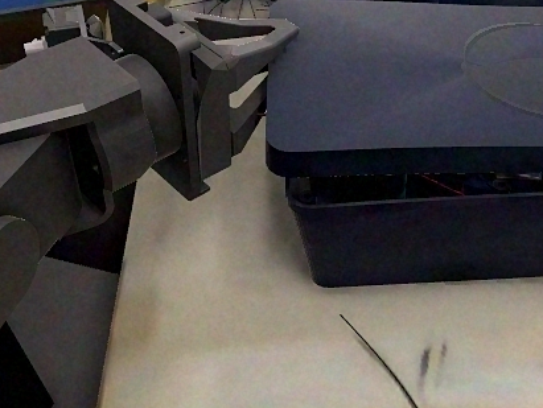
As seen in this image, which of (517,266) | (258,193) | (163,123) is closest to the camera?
(163,123)

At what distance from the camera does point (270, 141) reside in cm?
37.5

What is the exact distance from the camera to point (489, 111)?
0.39m

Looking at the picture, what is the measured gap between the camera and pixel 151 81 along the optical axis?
37.8 cm

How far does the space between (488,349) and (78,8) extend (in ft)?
1.04

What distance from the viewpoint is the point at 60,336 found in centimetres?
108.8

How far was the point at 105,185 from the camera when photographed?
37.0 cm

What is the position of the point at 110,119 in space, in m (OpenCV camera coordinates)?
(-0.076, -0.040, 0.354)

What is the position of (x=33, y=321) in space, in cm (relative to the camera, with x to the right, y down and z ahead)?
(-35.5, 17.6, 111.3)

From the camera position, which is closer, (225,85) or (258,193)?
(225,85)

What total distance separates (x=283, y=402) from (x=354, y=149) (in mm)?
153

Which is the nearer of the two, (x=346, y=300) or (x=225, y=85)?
(x=225, y=85)

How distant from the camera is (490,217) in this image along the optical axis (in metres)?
0.41

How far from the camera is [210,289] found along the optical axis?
485mm

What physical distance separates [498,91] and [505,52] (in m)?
0.04

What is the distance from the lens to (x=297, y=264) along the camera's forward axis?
0.49m

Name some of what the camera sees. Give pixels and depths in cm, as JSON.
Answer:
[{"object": "black speaker housing", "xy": [362, 60], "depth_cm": 42.4}]

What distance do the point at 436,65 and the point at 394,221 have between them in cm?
9.1
